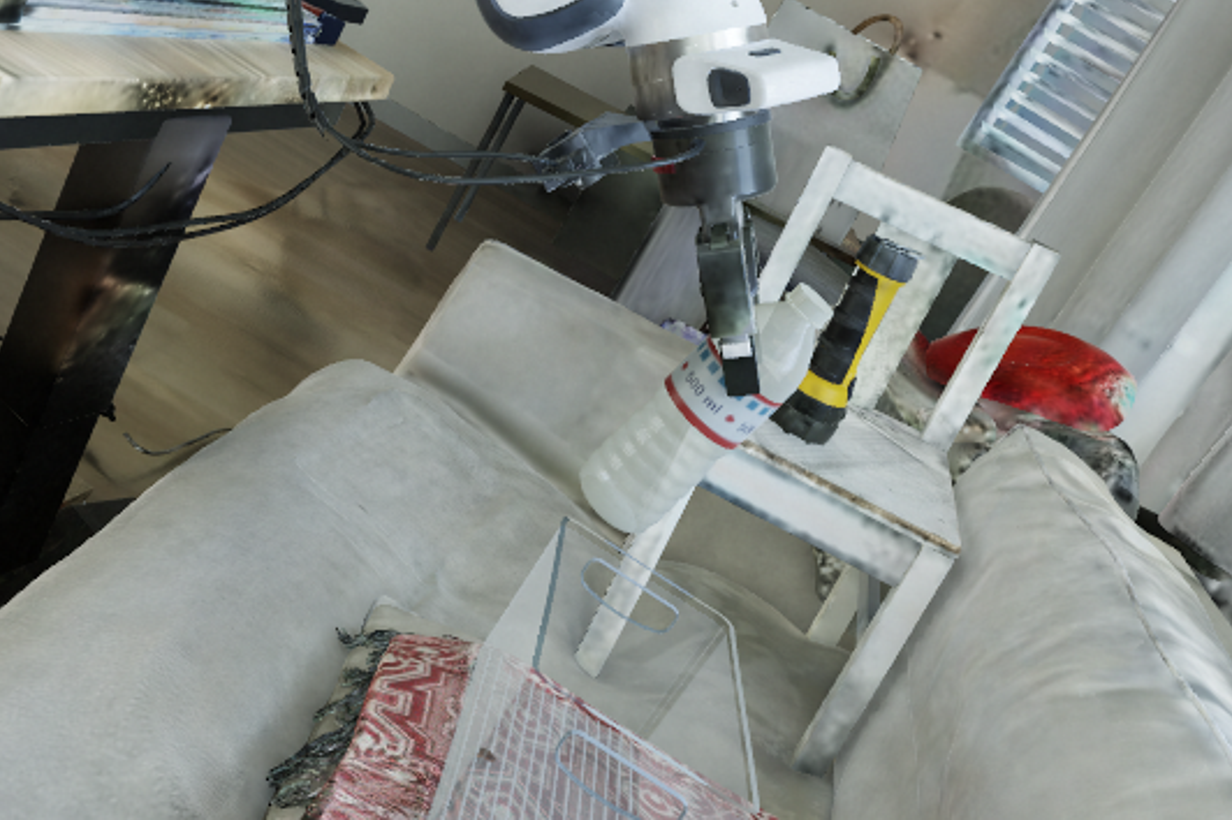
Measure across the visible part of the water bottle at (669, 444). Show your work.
Actual span ≈ 18.7 cm
Edges: (599, 515), (799, 315)
Span in pixels = √((799 - 599)² + (515 - 315)²) = 283 px
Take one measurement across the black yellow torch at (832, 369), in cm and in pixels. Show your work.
Actual span ≈ 17.0 cm
Edges: (796, 435), (884, 278)
Span in pixels = √((884 - 796)² + (435 - 278)²) = 180 px
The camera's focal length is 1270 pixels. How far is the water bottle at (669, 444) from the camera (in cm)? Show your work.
Depth = focal length · actual span / span in pixels = 1270 · 18.7 / 283 = 83.9 cm
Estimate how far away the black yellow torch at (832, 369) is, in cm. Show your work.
Depth = focal length · actual span / span in pixels = 1270 · 17.0 / 180 = 119.9 cm
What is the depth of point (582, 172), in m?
0.72
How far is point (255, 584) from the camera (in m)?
0.99
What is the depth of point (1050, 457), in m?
1.26
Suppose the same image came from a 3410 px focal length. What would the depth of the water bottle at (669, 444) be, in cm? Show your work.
Depth = focal length · actual span / span in pixels = 3410 · 18.7 / 283 = 225.3 cm
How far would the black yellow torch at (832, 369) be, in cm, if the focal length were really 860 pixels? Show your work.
Depth = focal length · actual span / span in pixels = 860 · 17.0 / 180 = 81.2 cm
